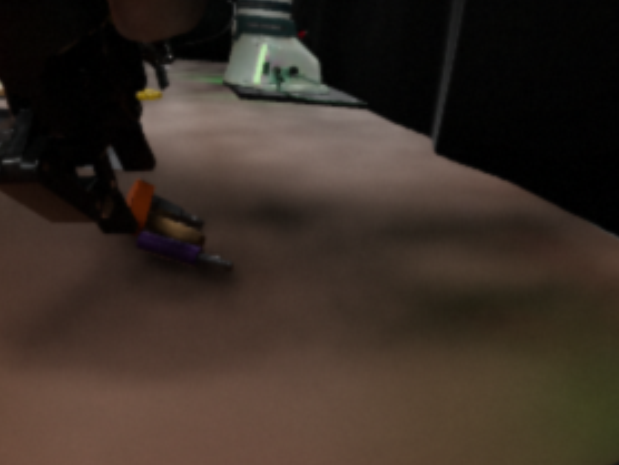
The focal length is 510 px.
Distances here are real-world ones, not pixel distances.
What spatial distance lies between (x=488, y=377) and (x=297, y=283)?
0.115 meters

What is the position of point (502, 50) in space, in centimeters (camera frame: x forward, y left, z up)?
(54.3, -23.4, 20.3)

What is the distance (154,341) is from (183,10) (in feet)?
0.460

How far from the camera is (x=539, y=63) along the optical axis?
0.499 meters

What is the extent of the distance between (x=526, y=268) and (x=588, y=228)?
0.151m

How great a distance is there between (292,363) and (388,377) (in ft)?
0.136

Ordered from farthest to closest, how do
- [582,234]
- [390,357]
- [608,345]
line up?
1. [582,234]
2. [608,345]
3. [390,357]

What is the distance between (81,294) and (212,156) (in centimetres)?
28.8

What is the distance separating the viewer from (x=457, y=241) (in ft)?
1.213

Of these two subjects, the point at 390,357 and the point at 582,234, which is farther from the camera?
the point at 582,234

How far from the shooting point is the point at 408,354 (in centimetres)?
23.0

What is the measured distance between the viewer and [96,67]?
223 mm

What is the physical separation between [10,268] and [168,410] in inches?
5.12

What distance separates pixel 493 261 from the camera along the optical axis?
0.342 m

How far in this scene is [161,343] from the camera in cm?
20.9

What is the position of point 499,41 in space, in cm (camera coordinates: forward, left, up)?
(54.4, -23.3, 21.5)

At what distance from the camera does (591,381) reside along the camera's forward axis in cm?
21.7

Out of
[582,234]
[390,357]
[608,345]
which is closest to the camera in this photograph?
[390,357]

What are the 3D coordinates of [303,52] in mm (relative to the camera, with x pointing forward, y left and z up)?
(964, 6, 357)

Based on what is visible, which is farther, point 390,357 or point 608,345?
point 608,345

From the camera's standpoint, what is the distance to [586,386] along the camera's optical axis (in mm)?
214

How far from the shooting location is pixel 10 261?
24.0cm
